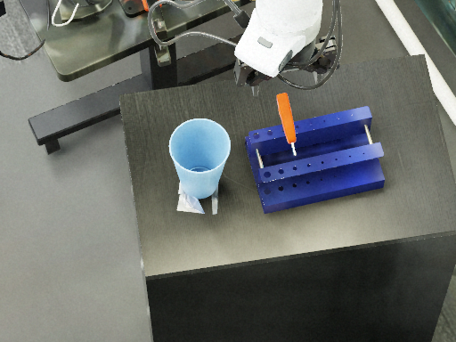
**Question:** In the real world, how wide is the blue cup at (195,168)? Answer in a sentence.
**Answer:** The real-world width of the blue cup at (195,168) is close to 0.3 feet.

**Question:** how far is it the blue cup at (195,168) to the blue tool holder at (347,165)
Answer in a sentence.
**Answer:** As the crow flies, the blue cup at (195,168) to the blue tool holder at (347,165) is 0.8 feet.

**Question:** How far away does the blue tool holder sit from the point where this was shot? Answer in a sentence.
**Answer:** The blue tool holder is at a depth of 8.4 feet.

